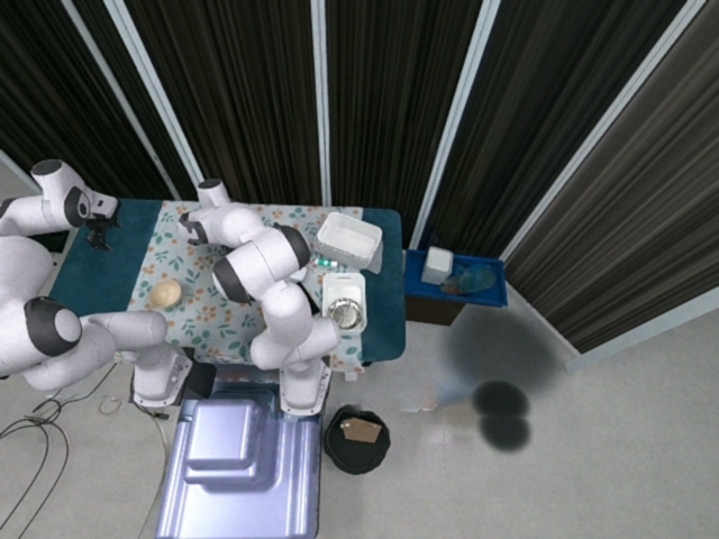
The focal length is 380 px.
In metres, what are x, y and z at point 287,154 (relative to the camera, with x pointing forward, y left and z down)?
(1.979, 0.380, -0.604)

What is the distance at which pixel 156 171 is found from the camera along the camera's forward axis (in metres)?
2.210

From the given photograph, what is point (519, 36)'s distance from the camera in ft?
3.853

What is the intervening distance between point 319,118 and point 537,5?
105.2 cm

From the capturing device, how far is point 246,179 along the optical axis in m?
1.995

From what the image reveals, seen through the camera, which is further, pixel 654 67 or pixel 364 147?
pixel 364 147

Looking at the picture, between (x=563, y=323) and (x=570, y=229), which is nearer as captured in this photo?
(x=570, y=229)

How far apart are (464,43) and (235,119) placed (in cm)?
99.9

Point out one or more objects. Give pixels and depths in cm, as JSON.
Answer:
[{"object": "black bin", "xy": [355, 464], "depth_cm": 168.5}, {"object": "brown box", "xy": [442, 316], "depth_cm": 214.6}, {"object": "white basin", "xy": [349, 241], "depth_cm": 163.2}]

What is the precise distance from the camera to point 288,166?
205.5 centimetres

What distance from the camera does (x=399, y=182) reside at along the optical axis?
194.7 centimetres

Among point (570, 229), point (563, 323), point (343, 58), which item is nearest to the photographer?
point (343, 58)

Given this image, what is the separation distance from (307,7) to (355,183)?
897 millimetres

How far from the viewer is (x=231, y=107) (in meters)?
1.623

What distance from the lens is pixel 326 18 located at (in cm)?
145.3

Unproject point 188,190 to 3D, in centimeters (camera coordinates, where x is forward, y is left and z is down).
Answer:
(210.0, 95.3, -44.1)

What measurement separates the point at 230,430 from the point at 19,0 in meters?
1.739

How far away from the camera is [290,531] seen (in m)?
1.432
